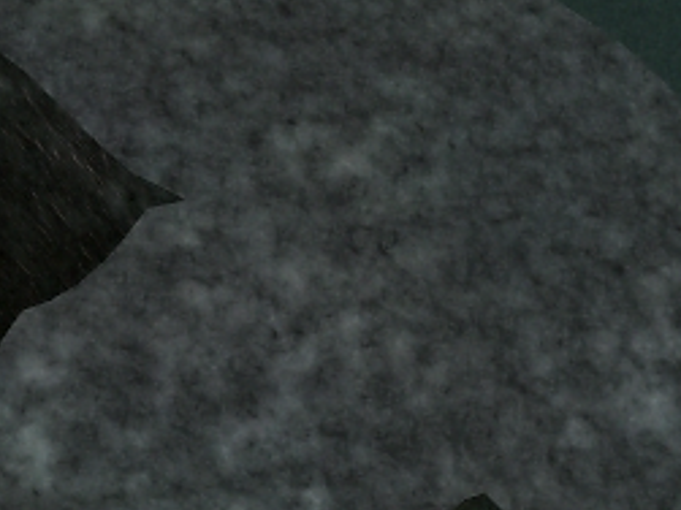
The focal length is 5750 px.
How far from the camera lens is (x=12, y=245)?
55.4 cm

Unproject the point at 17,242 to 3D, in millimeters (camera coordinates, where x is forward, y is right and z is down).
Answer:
(553, -31, -1)

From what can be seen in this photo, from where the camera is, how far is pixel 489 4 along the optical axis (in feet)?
1.74

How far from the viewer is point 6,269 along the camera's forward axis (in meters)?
0.56

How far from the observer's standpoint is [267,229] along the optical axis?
0.52 metres

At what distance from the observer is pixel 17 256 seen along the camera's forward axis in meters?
0.56

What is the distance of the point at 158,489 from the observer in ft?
1.65

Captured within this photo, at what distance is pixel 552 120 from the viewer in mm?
524

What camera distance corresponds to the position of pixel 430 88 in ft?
1.72

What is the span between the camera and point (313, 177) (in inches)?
20.45
